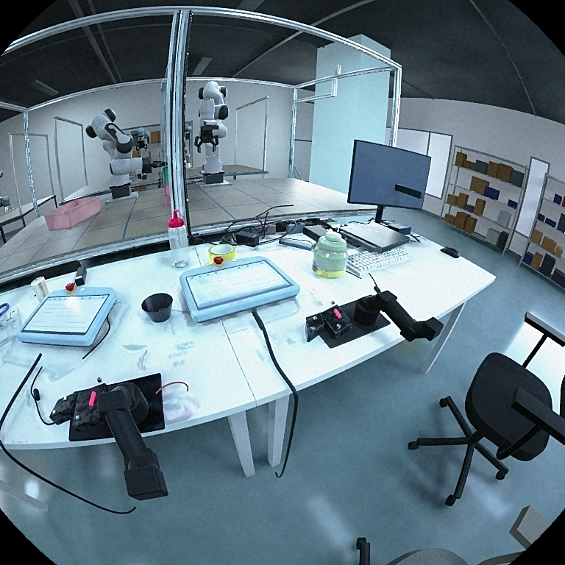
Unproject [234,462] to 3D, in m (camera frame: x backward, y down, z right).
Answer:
(-0.888, 0.794, -0.213)

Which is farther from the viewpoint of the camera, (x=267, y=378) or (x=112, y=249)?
(x=112, y=249)

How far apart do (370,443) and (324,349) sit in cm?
83.4

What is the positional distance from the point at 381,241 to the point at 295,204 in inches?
21.19

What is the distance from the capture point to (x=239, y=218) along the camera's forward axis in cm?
106.0

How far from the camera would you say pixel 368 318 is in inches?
23.00

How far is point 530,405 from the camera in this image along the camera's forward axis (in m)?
0.378

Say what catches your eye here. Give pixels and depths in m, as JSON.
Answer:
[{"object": "squeeze bottle", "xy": [176, 240], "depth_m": 0.761}, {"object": "keyboard", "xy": [378, 260], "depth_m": 0.897}, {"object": "pendant", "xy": [228, 288], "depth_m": 0.656}, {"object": "black container", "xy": [165, 304], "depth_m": 0.616}, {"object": "pink bin", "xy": [90, 206], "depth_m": 1.120}]

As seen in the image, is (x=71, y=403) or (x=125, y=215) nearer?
(x=71, y=403)

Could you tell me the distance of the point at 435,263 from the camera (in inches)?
38.58

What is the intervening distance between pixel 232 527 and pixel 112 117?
7.102 ft

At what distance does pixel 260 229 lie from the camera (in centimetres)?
108.1

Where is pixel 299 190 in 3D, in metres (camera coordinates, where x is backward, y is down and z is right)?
(-1.701, -0.655, 0.124)

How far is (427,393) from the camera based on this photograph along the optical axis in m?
1.205

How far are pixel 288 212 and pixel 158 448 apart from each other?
1.293 metres

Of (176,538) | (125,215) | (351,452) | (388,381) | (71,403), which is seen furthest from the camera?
(388,381)

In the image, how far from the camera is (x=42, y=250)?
2.463 ft

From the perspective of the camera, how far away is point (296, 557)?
521mm
